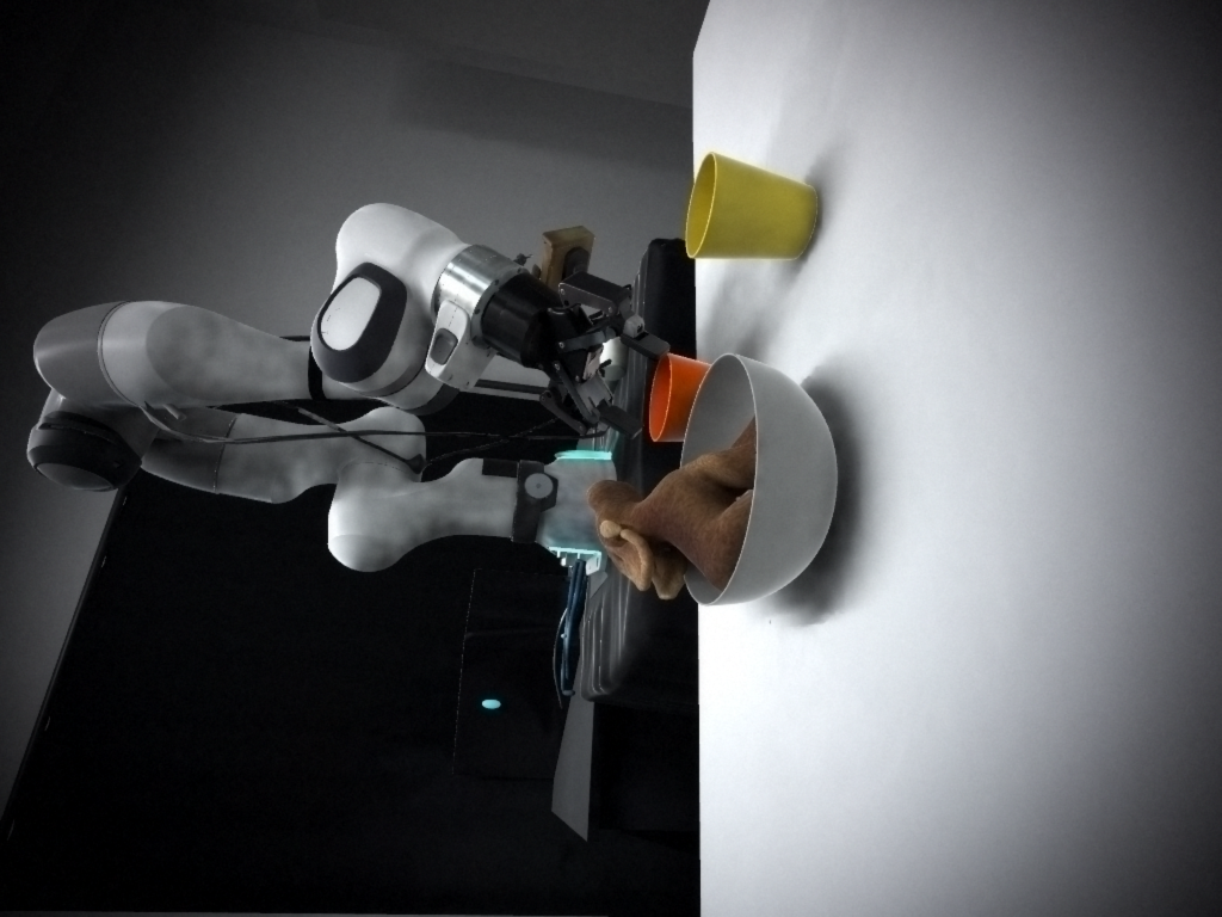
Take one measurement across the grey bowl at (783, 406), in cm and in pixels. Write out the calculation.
Actual size ≈ 14.5 cm
Edge pixels: (755, 360), (763, 596)
Size in pixels = sqrt((763 - 755)^2 + (596 - 360)^2) = 236 px
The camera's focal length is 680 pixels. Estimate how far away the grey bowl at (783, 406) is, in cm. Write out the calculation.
Distance = focal length * actual size / size in pixels = 680 * 14.5 / 236 = 41.8 cm
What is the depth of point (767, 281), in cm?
59.6
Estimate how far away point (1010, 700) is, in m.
0.270
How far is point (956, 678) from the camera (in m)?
0.302
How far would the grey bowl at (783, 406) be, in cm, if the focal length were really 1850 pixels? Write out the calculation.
Distance = focal length * actual size / size in pixels = 1850 * 14.5 / 236 = 113.7 cm
